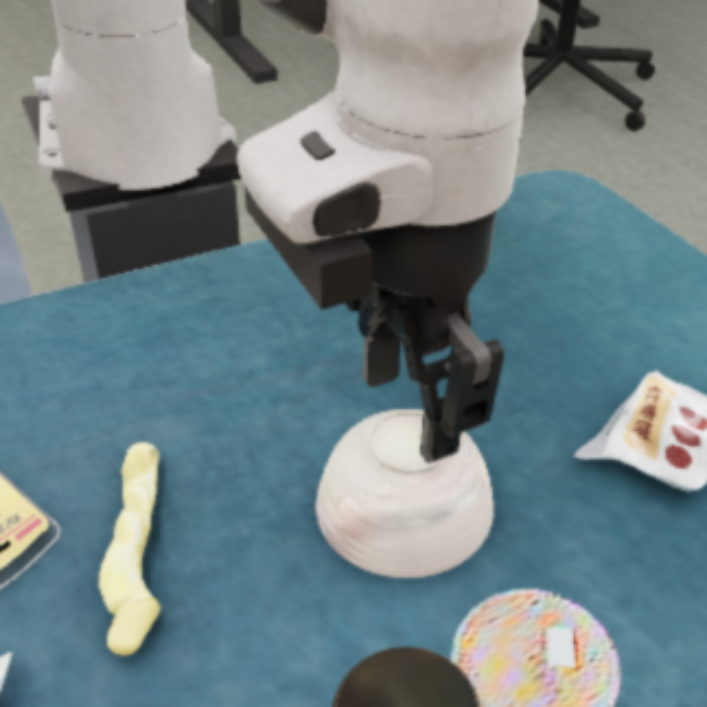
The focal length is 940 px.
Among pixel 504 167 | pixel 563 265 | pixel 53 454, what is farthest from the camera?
pixel 563 265

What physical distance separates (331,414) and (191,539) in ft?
0.458

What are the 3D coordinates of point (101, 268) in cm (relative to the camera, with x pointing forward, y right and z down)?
(93.1, -23.7, -8.2)

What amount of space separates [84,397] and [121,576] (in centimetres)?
18.5

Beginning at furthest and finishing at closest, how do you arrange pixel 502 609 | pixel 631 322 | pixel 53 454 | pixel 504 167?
pixel 631 322 → pixel 53 454 → pixel 502 609 → pixel 504 167

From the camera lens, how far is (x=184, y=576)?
1.938 feet

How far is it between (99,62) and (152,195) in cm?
13.3

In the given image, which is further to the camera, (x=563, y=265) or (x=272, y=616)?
(x=563, y=265)

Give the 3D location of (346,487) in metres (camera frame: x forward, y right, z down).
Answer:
(0.587, -0.003, 0.082)

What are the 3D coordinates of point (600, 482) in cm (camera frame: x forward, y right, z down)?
(64.6, 17.3, 9.0)

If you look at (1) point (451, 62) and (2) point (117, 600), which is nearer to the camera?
(1) point (451, 62)

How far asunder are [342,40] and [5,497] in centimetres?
37.3

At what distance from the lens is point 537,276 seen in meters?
0.827

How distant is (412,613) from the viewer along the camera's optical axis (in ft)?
1.866

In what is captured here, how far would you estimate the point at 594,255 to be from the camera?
854mm

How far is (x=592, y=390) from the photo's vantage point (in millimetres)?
716

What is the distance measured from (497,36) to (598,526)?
35.7 centimetres

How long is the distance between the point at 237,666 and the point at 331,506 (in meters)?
0.109

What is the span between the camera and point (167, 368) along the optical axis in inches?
28.80

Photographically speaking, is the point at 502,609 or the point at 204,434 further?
the point at 204,434

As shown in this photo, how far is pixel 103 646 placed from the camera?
1.824ft

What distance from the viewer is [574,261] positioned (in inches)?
33.29

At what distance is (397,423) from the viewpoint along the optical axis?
60.5 centimetres
